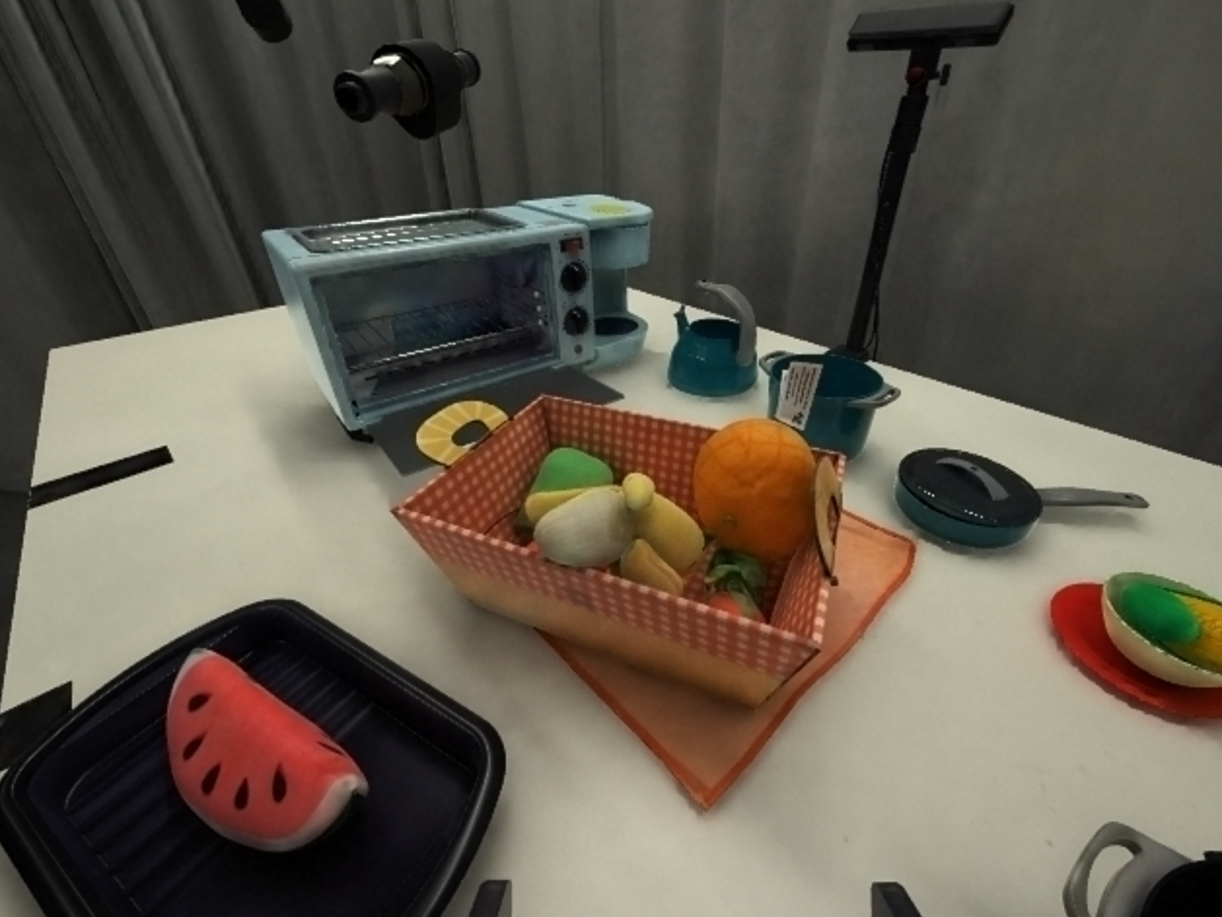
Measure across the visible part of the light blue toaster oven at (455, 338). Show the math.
Physical span: about 45.4 cm
Opposite edges: (305, 356), (641, 318)
Span in the image = sqrt((641 - 305)^2 + (356 - 318)^2) = 338 px
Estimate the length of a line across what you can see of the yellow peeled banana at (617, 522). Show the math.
Physical span: about 11.5 cm
Opposite edges: (528, 498), (702, 546)
Span in the image = sqrt((702 - 528)^2 + (546 - 498)^2) = 180 px
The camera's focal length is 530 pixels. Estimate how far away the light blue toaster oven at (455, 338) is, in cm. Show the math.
Depth = focal length * physical span / span in the image = 530 * 45.4 / 338 = 71.2 cm
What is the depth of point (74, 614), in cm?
39.4
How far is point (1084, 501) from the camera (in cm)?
45.9
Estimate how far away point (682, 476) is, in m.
0.438
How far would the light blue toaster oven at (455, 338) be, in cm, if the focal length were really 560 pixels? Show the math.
Depth = focal length * physical span / span in the image = 560 * 45.4 / 338 = 75.2 cm
